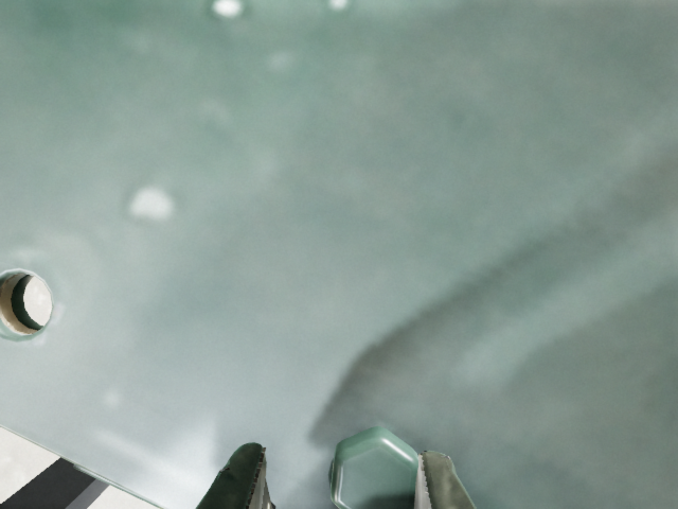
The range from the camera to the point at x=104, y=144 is 0.105 m.
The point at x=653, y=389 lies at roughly 0.104 m from the camera.
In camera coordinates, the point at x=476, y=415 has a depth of 0.105 m.
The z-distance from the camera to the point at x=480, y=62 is 0.103 m.
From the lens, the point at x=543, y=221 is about 0.104 m away.
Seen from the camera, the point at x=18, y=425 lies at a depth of 0.107 m.
